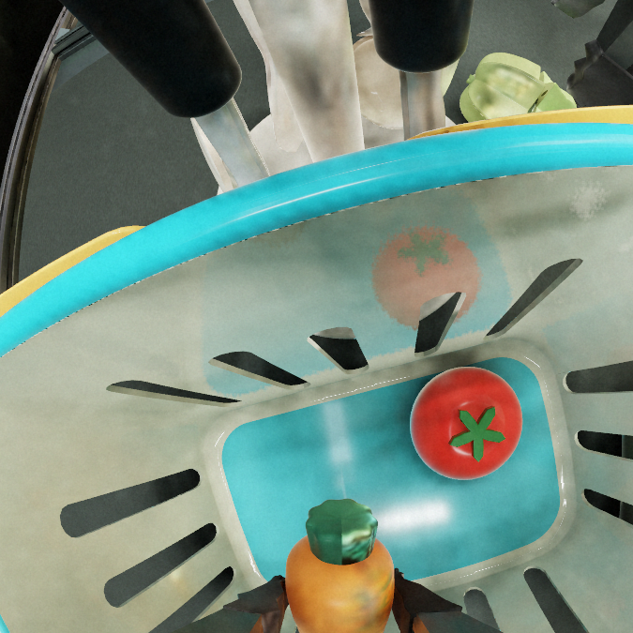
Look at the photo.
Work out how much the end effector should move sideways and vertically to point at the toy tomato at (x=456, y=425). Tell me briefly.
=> Move 0.041 m right and 0.053 m up.
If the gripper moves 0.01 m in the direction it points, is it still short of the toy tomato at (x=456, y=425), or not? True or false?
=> true
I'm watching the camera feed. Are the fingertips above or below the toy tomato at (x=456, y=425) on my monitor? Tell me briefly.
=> In the photo, the fingertips are below the toy tomato at (x=456, y=425).
